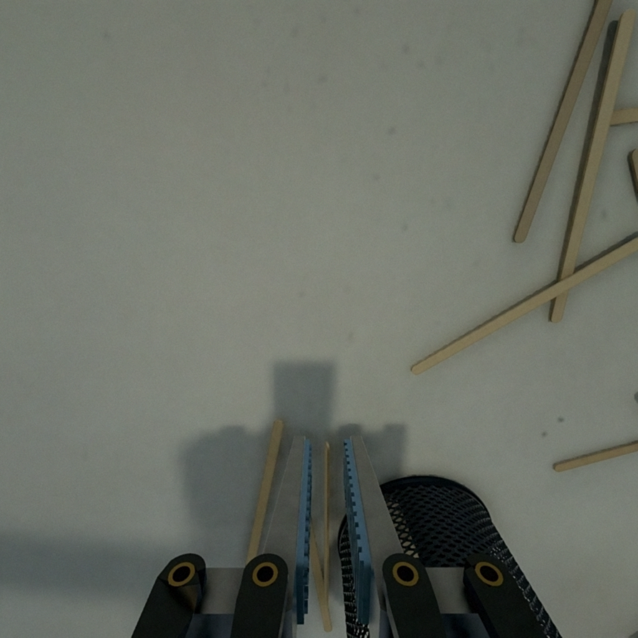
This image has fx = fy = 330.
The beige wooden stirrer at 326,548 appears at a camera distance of 176 mm.
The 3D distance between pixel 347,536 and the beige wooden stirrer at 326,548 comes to 19 mm.
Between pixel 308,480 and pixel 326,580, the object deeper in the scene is pixel 326,580.
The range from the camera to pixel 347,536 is 167 mm.
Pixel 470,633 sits 76 mm from the camera.
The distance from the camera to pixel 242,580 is 78 mm.
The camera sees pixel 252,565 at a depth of 82 mm.
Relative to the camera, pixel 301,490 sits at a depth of 116 mm.
